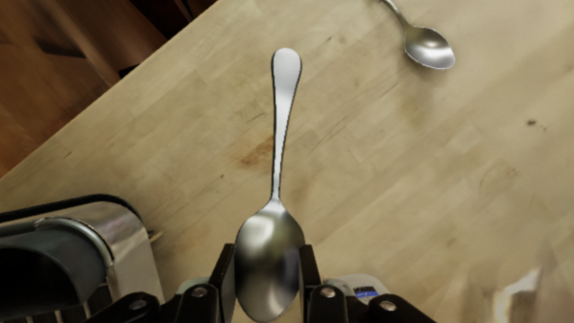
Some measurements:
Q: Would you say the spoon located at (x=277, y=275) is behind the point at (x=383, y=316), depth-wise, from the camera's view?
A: Yep.
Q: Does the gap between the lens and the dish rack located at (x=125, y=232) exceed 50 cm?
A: Nope.
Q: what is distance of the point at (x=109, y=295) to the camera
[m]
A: Somewhere near 0.304 m.
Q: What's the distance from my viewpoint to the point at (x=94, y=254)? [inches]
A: About 8.7 in.
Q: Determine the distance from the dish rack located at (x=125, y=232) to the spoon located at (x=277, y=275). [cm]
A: Roughly 18.8 cm in a straight line.
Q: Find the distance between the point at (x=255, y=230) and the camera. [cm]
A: That's 13.3 cm.
